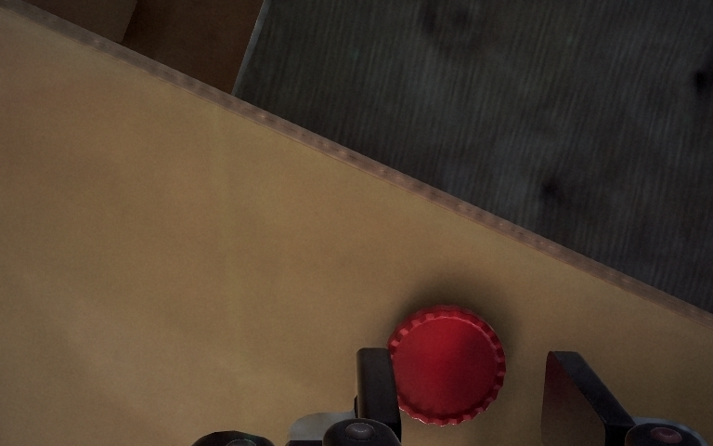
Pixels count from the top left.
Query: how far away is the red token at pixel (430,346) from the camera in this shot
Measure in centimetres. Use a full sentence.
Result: The depth of the red token at pixel (430,346) is 20.2 centimeters.
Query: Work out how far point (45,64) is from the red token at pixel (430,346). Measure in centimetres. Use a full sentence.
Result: The distance of point (45,64) from the red token at pixel (430,346) is about 12.2 centimeters.
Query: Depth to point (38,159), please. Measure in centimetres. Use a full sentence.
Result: Relative to the camera, point (38,159) sits at a depth of 19.5 centimeters.
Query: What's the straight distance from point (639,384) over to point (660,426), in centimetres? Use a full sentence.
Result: The distance separating point (639,384) and point (660,426) is roughly 9.0 centimeters.
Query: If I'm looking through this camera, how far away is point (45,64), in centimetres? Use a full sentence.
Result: Point (45,64) has a depth from the camera of 19.1 centimeters.
